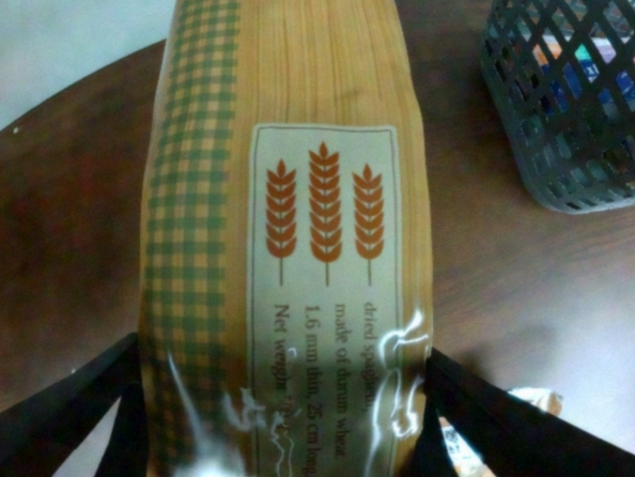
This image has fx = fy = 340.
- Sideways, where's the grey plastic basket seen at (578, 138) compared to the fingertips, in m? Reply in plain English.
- The side-to-side move that centers the gripper on the grey plastic basket seen at (578, 138) is 0.323 m to the right.
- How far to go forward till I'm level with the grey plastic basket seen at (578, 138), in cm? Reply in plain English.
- The axial distance from the jaws to the grey plastic basket seen at (578, 138) is 22.0 cm.
